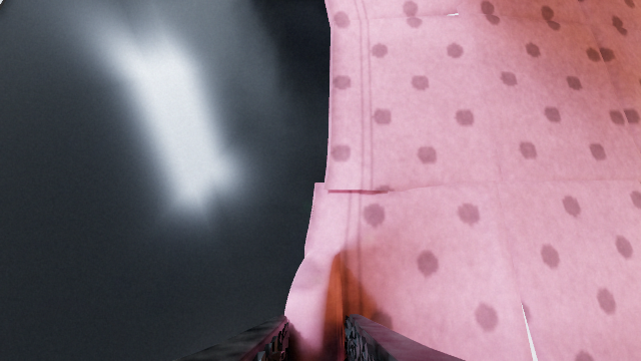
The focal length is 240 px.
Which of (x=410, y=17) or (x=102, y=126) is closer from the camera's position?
(x=410, y=17)

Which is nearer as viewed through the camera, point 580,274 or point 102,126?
point 580,274

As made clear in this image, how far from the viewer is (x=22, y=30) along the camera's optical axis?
483 millimetres

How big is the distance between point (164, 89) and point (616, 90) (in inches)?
20.70

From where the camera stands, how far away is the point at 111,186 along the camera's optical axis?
354 millimetres

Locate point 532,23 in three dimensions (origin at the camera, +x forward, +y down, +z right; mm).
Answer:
(122, -81, 110)

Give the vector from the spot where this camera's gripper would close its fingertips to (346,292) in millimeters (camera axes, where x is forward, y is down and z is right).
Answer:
(6, -8, 8)

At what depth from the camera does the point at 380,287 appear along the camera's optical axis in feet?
0.261

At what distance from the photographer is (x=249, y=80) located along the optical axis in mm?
408

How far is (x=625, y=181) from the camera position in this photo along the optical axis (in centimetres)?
10.5

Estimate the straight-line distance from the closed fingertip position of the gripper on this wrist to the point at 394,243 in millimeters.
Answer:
39

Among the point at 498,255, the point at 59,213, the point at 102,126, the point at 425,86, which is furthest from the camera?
the point at 102,126

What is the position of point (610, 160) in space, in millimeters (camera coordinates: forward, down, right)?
(106, -9, 131)

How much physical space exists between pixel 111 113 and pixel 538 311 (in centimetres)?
55.9

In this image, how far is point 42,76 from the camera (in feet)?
1.433

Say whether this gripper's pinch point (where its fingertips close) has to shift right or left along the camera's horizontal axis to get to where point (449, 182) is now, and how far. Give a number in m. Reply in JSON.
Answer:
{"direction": "right", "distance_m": 0.053}

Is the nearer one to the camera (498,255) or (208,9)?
(498,255)

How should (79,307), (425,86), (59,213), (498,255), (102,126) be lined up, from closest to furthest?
(498,255)
(425,86)
(79,307)
(59,213)
(102,126)

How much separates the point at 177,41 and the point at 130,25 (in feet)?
0.389

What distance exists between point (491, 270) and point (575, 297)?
0.033 meters

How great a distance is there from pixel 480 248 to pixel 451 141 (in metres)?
0.044

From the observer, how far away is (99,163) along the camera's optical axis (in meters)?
0.368

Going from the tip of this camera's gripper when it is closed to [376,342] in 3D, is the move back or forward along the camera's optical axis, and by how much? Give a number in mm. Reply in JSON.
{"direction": "back", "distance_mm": 32}

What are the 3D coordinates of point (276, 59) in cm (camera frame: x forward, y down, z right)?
(42.1, -21.6, -7.8)

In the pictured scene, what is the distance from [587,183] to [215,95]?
17.47 inches

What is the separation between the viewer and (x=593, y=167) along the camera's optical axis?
0.104 meters

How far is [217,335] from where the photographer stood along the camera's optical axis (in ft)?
0.921
